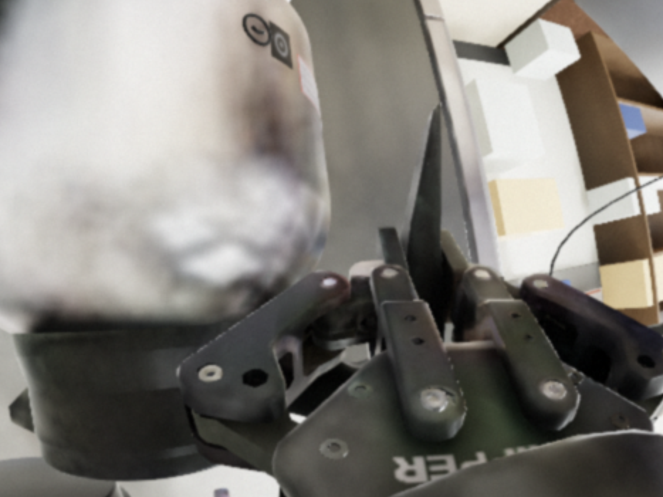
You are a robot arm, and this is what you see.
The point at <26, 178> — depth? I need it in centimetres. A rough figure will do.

8 centimeters.

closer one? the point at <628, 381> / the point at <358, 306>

The point at <628, 381>.

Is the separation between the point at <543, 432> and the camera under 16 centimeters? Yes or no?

Yes.

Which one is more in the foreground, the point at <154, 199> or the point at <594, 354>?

The point at <154, 199>.

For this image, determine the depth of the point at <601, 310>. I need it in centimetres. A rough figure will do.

11 centimeters.

